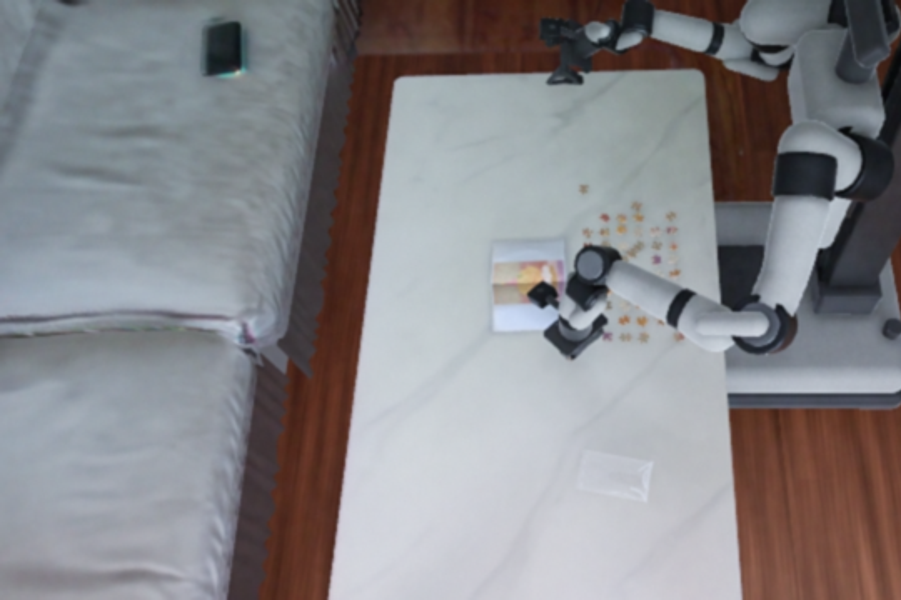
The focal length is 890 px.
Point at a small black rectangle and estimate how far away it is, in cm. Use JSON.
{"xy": [212, 62], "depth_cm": 210.4}
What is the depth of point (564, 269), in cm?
179.4
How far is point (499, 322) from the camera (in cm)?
174.9
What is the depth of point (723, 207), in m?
2.098
